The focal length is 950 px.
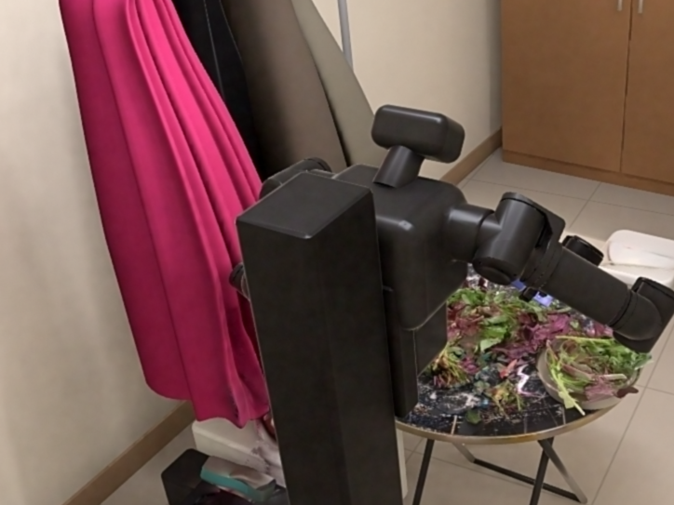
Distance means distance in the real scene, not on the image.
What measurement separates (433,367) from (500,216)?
2.274 feet

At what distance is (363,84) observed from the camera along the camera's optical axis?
373.5cm

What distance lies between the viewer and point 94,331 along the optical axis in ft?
9.387

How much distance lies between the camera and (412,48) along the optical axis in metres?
3.980

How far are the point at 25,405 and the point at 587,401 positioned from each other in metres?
1.577

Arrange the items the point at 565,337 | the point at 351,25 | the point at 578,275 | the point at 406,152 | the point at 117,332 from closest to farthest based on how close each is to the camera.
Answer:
the point at 578,275, the point at 406,152, the point at 565,337, the point at 117,332, the point at 351,25

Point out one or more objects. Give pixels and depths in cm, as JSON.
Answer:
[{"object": "salad greens", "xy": [590, 371], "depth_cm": 207.8}]

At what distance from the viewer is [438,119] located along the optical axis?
1643 millimetres

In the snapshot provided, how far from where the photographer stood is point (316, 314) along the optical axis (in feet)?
4.790

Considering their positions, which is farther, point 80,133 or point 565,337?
point 80,133

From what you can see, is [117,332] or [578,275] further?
[117,332]

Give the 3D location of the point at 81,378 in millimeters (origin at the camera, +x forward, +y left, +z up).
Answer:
(2861, 746, -373)

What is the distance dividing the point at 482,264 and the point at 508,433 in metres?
0.602

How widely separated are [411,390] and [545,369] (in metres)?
0.558

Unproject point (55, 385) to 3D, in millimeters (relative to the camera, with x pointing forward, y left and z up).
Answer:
(2784, 798, -381)

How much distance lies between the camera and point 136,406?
3.083 metres

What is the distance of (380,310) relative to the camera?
5.263 feet

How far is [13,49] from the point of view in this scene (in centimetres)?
242.9
